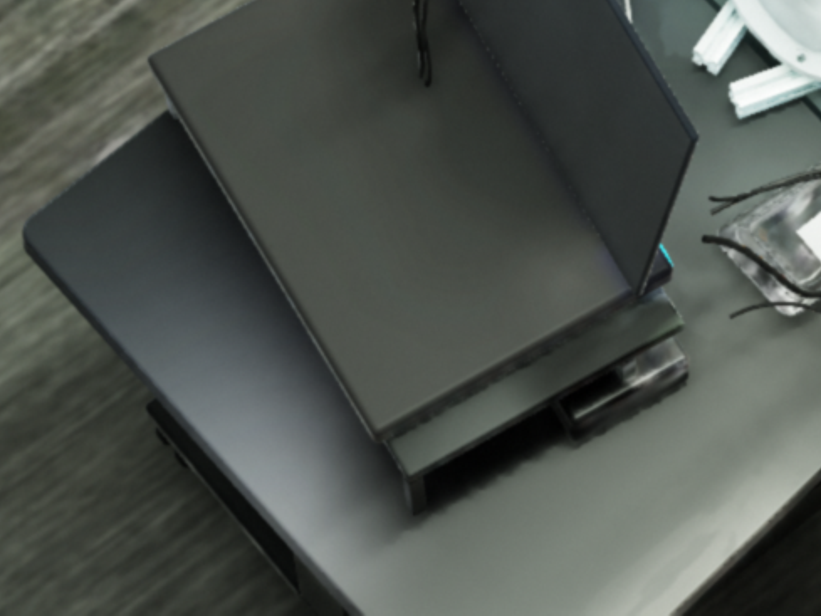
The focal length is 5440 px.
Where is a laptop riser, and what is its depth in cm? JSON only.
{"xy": [628, 323], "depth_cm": 459.1}
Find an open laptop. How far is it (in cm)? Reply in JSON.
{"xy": [529, 29], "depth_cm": 455.3}
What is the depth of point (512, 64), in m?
4.62
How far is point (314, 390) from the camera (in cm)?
467.5
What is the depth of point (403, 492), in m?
4.64
